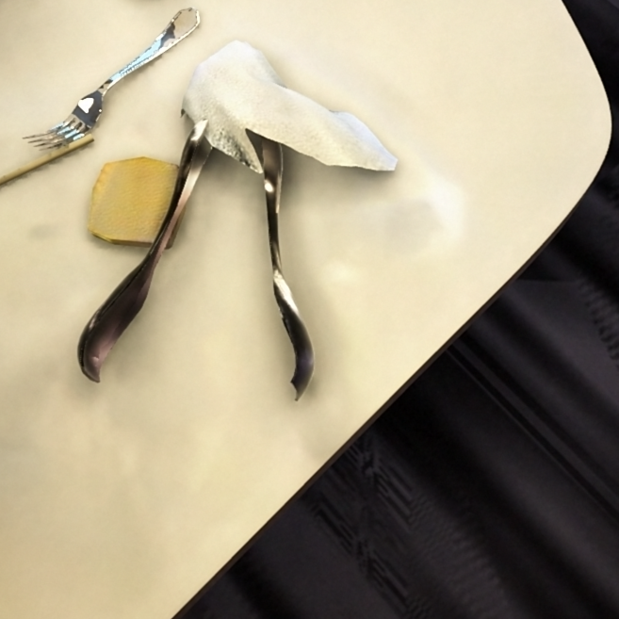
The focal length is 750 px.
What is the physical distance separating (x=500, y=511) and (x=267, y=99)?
2.859 ft

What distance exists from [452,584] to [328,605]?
195 millimetres

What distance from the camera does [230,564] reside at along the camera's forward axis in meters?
0.502

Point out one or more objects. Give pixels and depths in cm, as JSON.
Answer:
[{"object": "crumpled white paper", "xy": [298, 122], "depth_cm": 55.4}, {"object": "wooden skewer", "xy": [3, 179], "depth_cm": 58.6}, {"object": "metal fork", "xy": [184, 18], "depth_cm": 63.4}]

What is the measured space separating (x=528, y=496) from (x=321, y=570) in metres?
0.351

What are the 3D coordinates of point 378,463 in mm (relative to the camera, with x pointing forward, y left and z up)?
(1241, -115, -252)

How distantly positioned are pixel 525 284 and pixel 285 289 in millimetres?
917

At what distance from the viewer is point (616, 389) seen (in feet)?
4.117

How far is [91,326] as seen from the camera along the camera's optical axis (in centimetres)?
49.2

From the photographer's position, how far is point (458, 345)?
1.300 metres

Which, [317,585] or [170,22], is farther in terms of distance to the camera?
[317,585]

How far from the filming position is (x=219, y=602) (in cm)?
118.6

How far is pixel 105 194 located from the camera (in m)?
0.571

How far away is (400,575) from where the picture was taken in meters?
1.180

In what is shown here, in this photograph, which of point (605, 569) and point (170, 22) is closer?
point (170, 22)

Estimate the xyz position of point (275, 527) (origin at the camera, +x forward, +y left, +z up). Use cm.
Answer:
(121.8, 5.2, -34.6)

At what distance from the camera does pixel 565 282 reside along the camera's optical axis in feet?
4.354
